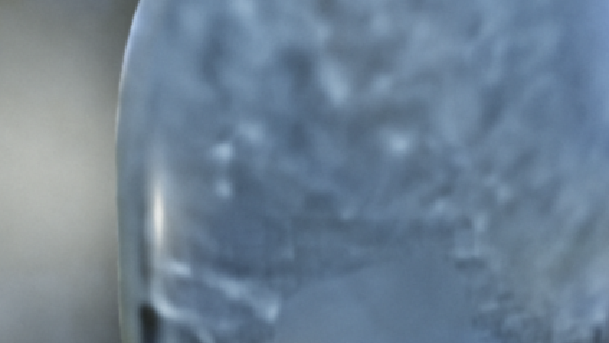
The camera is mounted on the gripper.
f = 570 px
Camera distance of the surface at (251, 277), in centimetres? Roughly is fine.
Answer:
approximately 6 cm
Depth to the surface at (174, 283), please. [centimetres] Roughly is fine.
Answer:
approximately 6 cm
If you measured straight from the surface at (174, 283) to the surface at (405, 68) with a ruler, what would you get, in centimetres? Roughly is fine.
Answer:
approximately 4 cm
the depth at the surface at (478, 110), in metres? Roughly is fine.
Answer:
approximately 0.07 m
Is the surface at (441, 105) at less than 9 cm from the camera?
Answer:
yes
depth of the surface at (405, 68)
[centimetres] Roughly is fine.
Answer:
approximately 7 cm
